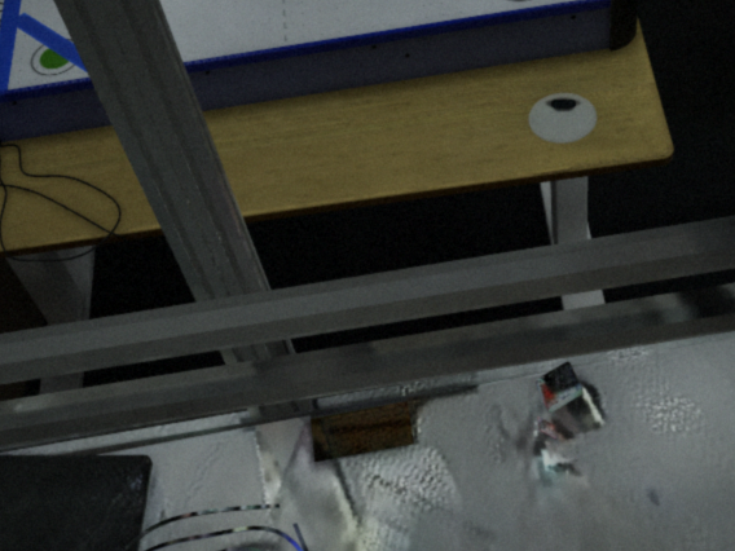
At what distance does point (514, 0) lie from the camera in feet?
5.64

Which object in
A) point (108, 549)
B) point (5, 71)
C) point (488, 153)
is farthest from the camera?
point (5, 71)

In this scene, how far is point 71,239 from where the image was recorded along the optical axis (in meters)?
1.69

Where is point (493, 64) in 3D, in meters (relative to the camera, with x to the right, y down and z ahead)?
(0.187, -0.314, 1.767)

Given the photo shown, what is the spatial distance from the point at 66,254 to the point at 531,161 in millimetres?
1295

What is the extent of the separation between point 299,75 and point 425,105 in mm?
191

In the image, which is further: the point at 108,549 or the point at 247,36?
the point at 247,36

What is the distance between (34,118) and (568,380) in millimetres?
900

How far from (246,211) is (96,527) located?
490mm

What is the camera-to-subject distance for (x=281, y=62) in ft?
5.70

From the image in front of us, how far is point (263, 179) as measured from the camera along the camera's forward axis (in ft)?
5.60

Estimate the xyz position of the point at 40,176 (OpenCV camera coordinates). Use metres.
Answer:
(-0.484, -0.147, 1.771)

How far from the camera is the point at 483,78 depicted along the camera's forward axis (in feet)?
5.78

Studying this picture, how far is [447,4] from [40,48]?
0.62 meters

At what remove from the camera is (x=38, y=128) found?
5.935 feet

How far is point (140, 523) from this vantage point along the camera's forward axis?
1.42 meters

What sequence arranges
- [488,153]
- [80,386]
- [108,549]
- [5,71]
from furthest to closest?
[80,386]
[5,71]
[488,153]
[108,549]

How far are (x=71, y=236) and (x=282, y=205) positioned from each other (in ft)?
1.00

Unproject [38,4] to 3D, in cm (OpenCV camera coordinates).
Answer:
(-51.5, -42.4, 187.1)

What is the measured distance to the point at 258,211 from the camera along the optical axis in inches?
65.90

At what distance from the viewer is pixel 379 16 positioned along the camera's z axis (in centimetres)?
174.2

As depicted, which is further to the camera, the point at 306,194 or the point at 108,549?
the point at 306,194

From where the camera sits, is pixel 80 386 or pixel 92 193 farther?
pixel 80 386
